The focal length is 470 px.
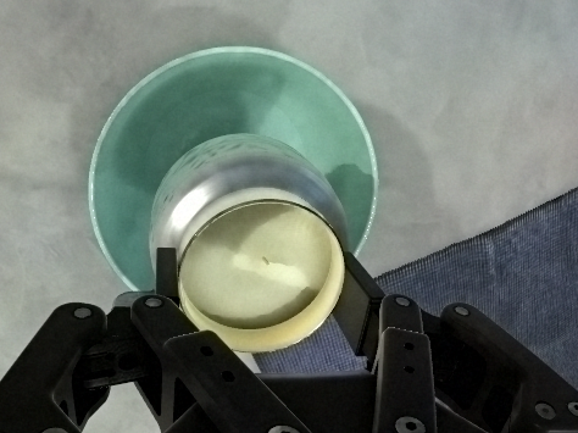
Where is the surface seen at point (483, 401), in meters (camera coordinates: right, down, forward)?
(0.057, 0.049, 0.118)

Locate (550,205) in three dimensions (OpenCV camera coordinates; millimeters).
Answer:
(232, -12, 371)

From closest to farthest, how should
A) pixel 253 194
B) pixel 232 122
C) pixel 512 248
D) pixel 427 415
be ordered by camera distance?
pixel 427 415, pixel 253 194, pixel 232 122, pixel 512 248

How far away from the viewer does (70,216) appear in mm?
286

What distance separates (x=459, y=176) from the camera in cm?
34.3

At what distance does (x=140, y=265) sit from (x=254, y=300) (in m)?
0.104

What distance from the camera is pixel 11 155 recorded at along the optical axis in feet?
0.861

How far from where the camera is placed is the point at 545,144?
13.93 inches

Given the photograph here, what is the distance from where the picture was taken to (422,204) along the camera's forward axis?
1.126 ft

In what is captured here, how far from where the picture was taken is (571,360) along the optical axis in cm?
45.5

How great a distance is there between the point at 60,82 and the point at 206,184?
0.538 ft

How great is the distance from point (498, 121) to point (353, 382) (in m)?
0.299

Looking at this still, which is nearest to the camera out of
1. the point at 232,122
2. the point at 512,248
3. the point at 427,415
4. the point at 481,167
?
the point at 427,415

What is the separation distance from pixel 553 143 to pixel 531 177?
36 mm

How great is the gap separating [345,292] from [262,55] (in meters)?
0.119

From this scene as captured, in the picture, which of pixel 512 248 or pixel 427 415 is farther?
pixel 512 248

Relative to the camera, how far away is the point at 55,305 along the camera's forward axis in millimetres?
304

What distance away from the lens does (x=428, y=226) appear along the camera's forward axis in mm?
351

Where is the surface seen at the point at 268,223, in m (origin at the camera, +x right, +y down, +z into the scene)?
(-0.007, 0.003, 0.167)

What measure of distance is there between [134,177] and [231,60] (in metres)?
0.091

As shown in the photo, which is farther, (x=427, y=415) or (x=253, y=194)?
(x=253, y=194)

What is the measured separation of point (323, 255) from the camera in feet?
0.577
